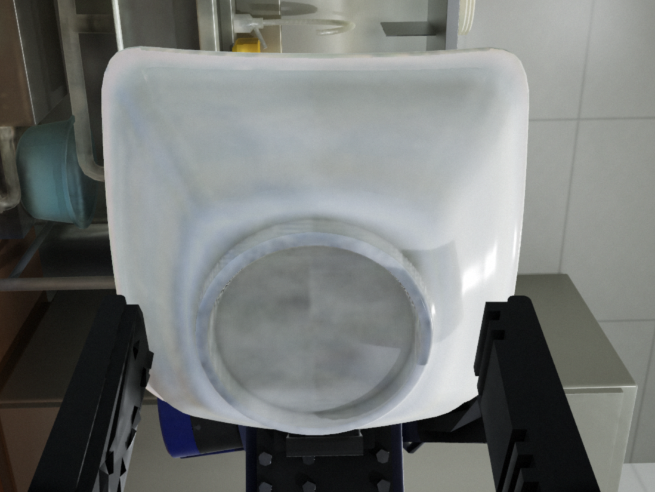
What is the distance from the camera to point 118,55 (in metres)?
0.151

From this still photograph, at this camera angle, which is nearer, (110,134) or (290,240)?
(290,240)

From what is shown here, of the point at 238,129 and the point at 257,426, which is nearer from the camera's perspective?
the point at 238,129

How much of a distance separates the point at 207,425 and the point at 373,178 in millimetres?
323

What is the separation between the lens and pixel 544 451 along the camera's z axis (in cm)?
10.6

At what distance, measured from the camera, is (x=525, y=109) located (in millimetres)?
153

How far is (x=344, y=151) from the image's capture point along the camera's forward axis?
13.3 centimetres

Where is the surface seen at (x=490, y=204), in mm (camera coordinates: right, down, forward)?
(29, -7, 143)

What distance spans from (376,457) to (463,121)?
115 mm

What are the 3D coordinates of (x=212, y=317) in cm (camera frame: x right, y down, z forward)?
(-1.9, 1.2, 13.3)

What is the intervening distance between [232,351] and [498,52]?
0.074m

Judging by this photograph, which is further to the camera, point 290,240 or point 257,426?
point 257,426

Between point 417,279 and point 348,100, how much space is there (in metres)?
0.033

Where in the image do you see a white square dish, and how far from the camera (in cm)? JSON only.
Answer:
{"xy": [349, 239], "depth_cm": 12.6}

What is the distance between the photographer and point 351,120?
136 millimetres

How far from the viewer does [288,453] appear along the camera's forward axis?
0.531ft

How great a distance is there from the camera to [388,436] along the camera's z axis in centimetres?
22.4

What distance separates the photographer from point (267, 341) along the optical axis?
137mm
